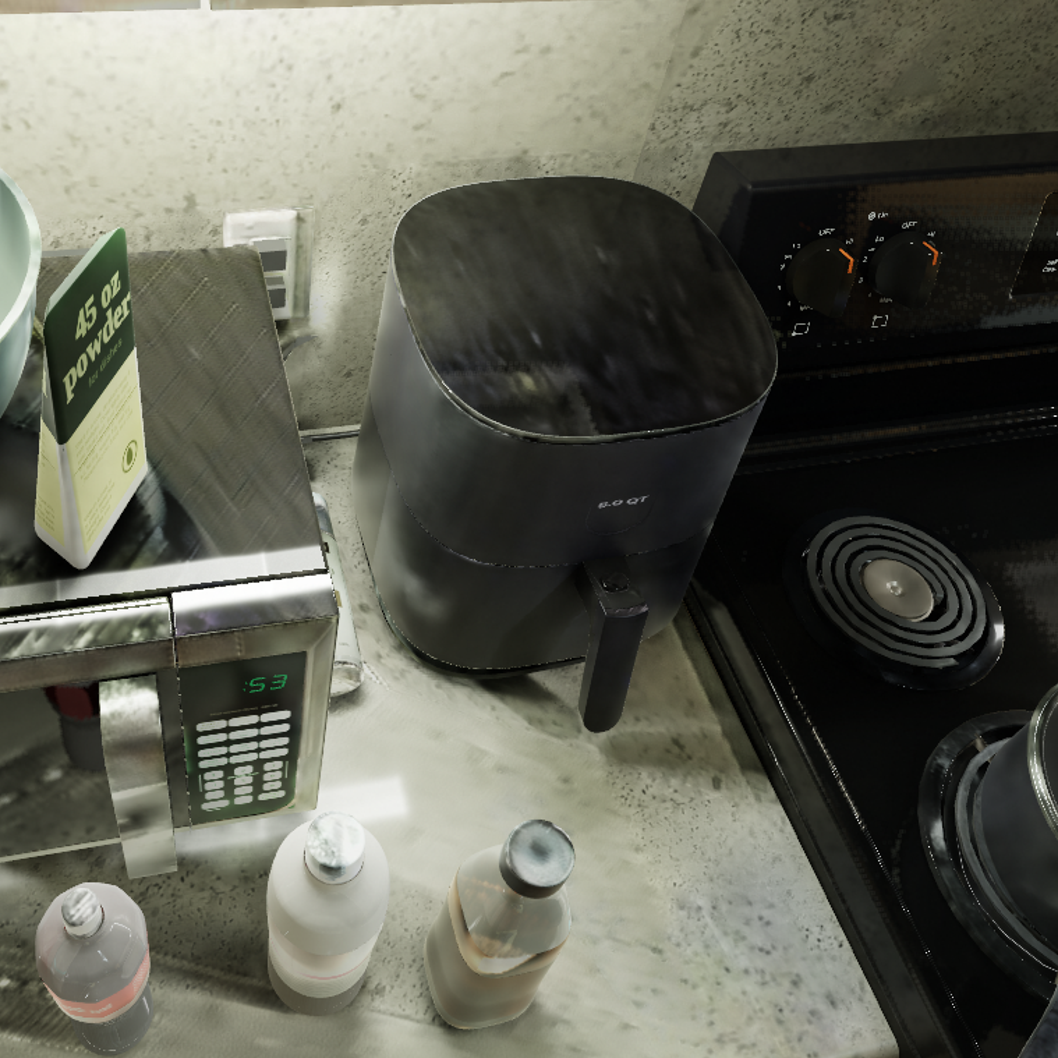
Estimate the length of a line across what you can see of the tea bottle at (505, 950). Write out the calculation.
Real size ≈ 7.2 cm
Edges: (439, 912), (546, 974)
Size in the image = √((546 − 439)² + (974 − 912)²) = 124 px
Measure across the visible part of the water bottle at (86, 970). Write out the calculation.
Real size ≈ 6.4 cm
Edges: (39, 974), (150, 965)
Size in the image = √((150 − 39)² + (974 − 965)²) = 111 px
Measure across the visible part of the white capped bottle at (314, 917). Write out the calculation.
Real size ≈ 6.6 cm
Edges: (267, 911), (381, 927)
Size in the image = √((381 − 267)² + (927 − 911)²) = 115 px
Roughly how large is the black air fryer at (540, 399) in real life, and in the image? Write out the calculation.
Real size ≈ 41.1 cm
Edges: (428, 668), (631, 181)
Size in the image = √((631 − 428)² + (668 − 181)²) = 528 px
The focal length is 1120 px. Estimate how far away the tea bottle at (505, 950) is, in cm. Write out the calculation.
Depth = focal length × real size ÷ size in the image = 1120 × 7.2 ÷ 124 = 65.0 cm
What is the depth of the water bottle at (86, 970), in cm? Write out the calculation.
Depth = focal length × real size ÷ size in the image = 1120 × 6.4 ÷ 111 = 64.6 cm
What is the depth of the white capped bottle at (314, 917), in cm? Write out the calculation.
Depth = focal length × real size ÷ size in the image = 1120 × 6.6 ÷ 115 = 64.3 cm
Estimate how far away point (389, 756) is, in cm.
85.6
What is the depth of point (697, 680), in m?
0.924
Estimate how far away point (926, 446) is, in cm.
104.5
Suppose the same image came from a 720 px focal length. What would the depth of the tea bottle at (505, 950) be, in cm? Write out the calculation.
Depth = focal length × real size ÷ size in the image = 720 × 7.2 ÷ 124 = 41.8 cm
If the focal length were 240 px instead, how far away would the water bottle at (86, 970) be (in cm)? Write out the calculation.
Depth = focal length × real size ÷ size in the image = 240 × 6.4 ÷ 111 = 13.8 cm
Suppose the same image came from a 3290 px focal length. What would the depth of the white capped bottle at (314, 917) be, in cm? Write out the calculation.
Depth = focal length × real size ÷ size in the image = 3290 × 6.6 ÷ 115 = 188.8 cm
